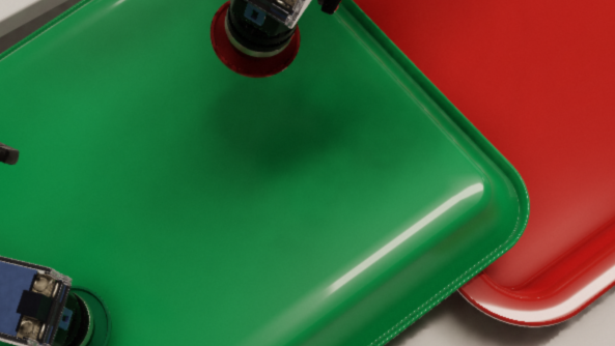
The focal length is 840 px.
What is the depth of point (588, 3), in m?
0.484
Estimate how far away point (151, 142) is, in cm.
41.0
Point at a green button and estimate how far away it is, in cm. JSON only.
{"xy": [73, 318], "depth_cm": 34.1}
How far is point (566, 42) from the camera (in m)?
0.472
